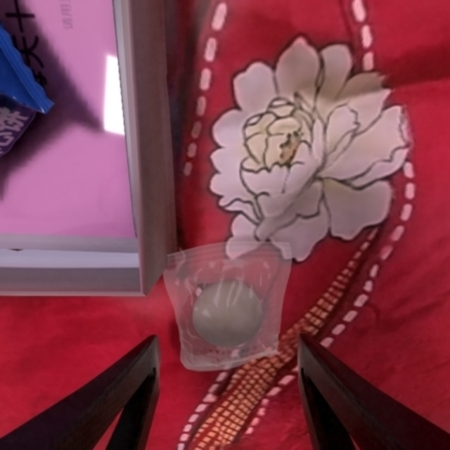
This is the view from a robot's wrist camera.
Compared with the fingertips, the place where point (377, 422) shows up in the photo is lower.
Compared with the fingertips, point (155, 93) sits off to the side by 2.5 centimeters to the left.
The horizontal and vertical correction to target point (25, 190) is 9.0 centimeters to the left and 6.5 centimeters up.
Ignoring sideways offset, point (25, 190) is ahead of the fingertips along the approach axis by 2.1 centimeters.
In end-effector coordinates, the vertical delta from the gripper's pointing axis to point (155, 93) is 10.0 centimeters up.
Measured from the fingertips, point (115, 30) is 13.2 centimeters away.
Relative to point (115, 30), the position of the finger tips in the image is lower.
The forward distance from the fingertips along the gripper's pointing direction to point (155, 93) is 1.0 centimeters.
